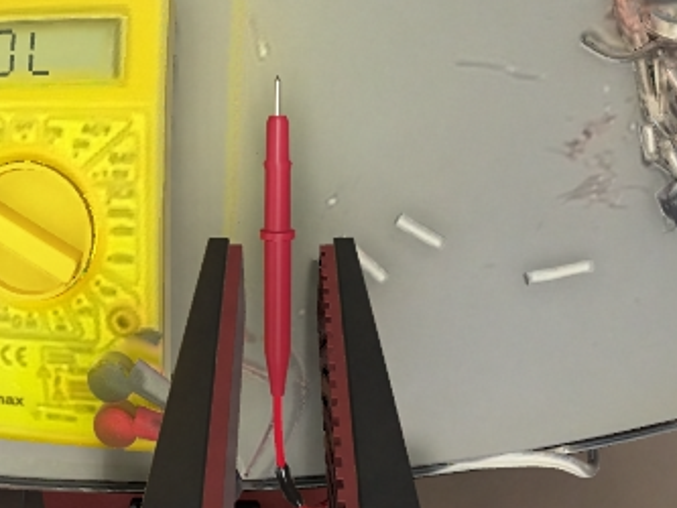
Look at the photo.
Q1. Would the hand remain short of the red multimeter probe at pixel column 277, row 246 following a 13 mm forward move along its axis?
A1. yes

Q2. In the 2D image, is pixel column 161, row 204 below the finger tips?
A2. No.

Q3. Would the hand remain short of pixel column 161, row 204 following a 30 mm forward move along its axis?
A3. no

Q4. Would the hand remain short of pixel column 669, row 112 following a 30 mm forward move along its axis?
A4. yes

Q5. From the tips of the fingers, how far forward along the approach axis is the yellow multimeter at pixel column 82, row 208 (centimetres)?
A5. Along the tool axis, the yellow multimeter at pixel column 82, row 208 sits beyond the tool tip by 1.7 cm.

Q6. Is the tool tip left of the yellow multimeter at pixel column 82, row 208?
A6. no

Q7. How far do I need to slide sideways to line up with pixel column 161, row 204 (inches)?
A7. The off-center distance of pixel column 161, row 204 from the gripper centerline is 1.2 in left.

